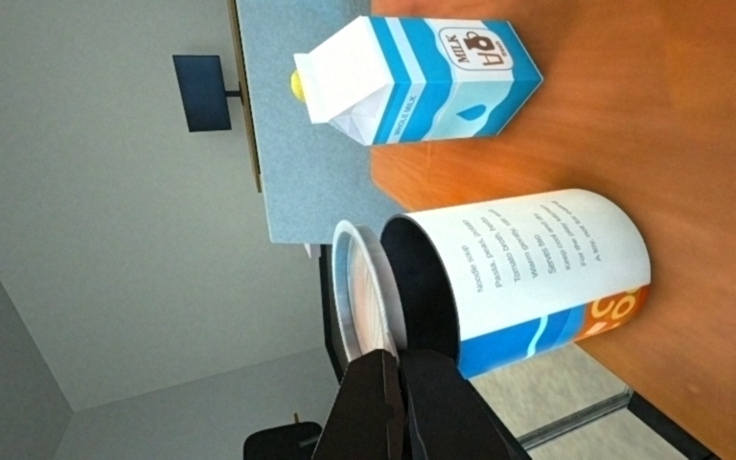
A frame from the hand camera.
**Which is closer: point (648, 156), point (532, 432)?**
point (648, 156)

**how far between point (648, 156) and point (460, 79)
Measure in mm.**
approximately 72 millimetres

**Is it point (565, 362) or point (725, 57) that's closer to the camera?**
point (725, 57)

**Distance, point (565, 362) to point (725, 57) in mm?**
approximately 1112 millimetres

